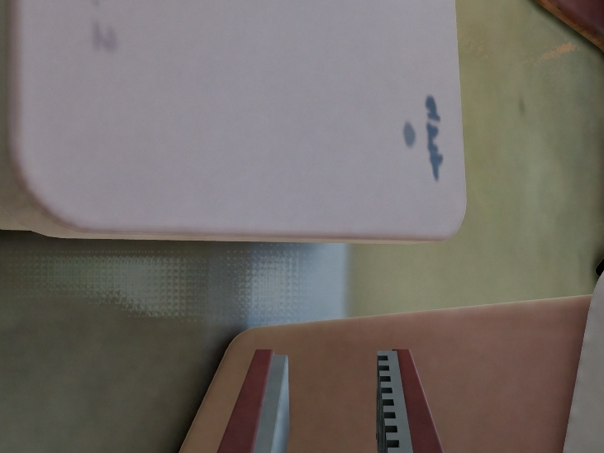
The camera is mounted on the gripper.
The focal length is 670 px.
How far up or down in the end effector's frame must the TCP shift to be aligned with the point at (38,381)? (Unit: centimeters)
down: 4.1
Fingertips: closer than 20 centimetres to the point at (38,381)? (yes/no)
yes
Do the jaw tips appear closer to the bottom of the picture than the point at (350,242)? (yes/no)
yes
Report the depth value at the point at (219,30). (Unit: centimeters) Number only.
20.2
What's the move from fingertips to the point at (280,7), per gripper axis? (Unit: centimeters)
left: 1.8, up: 7.8, forward: 10.8
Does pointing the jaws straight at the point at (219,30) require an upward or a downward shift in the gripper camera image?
up
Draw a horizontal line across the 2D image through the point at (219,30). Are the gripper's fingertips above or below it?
below
